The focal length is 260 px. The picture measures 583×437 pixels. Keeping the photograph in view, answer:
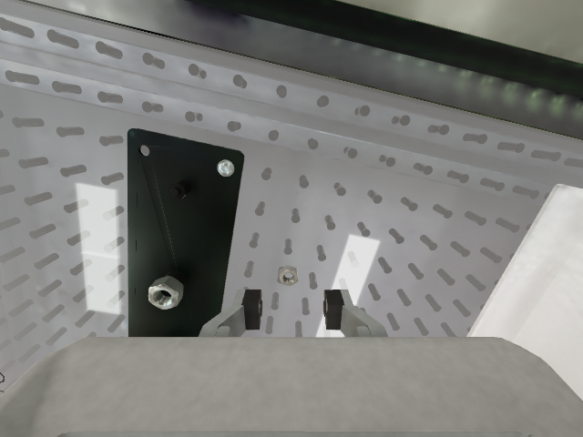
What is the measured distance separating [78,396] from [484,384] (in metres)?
0.140

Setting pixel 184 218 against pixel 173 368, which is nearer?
pixel 173 368

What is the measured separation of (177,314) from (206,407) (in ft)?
0.433

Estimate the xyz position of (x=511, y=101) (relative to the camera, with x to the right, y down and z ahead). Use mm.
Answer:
(170, -91, 203)

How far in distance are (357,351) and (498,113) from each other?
0.217m

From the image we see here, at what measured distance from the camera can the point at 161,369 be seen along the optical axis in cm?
9.8

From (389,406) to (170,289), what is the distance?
0.138 m

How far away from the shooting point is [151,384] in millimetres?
92

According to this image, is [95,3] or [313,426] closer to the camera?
[313,426]

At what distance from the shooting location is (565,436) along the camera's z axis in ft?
0.254

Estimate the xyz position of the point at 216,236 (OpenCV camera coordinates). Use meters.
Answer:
(-0.051, 0.012, 0.179)

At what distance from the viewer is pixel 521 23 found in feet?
0.418

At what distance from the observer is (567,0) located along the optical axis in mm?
124

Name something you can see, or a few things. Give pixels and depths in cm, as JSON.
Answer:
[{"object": "metal hex nut", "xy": [161, 283], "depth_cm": 16.8}, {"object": "small metal nut", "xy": [286, 270], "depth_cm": 18.4}]

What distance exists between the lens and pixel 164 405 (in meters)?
0.086

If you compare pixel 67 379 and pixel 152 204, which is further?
pixel 152 204

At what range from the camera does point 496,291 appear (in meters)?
0.196

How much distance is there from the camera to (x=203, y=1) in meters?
0.161
